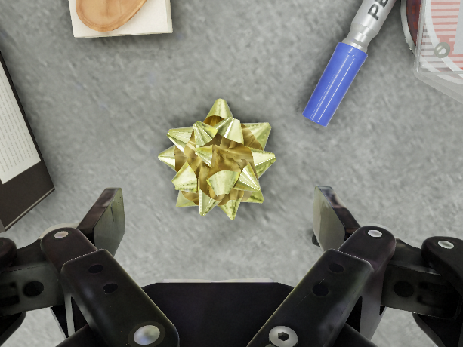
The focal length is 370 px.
how far r the fingers from the gold bow at pixel (229,173)
Roughly 3.1 centimeters
how far r the fingers from the point at (153,255)
Roughly 10.4 centimeters
how far r the fingers from the point at (106,47)
Roughly 11.3 centimeters
how far r the fingers from the point at (139,163)
Roughly 8.0 centimeters
